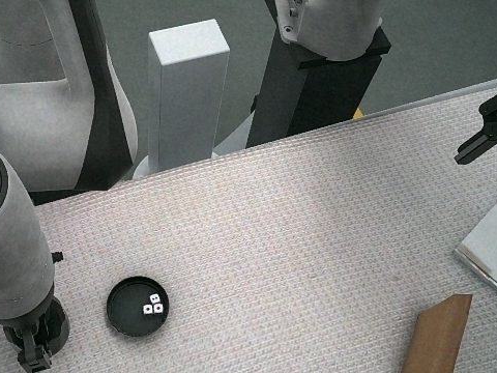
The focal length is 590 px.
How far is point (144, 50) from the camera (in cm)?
190.8
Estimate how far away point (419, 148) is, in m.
0.94
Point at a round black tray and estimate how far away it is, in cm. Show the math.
Location: (126, 319)
Endpoints: (138, 275), (138, 338)
Apparent size = 338 - 275 = 63 px
Actual size ≈ 8.5 cm
Distance = focal length * actual size / apparent size = 590 * 8.5 / 63 = 79.6 cm
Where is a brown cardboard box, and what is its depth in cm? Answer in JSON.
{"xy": [435, 326], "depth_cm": 72.9}
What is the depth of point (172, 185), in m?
0.88
